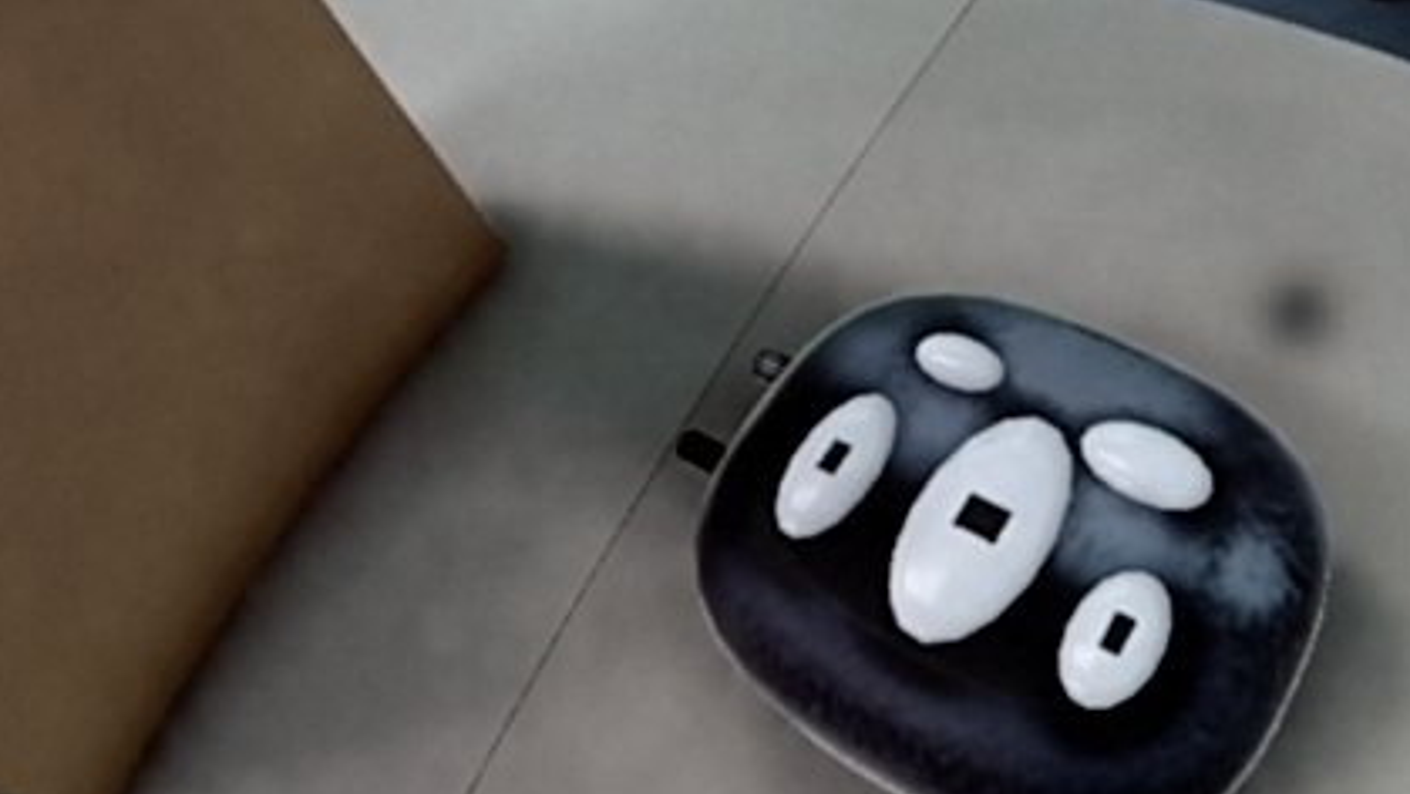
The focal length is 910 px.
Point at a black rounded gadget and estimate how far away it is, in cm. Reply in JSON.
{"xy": [1098, 698], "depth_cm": 7.5}
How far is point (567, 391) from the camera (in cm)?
14.0
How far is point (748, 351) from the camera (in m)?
0.135
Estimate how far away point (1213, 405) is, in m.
0.086
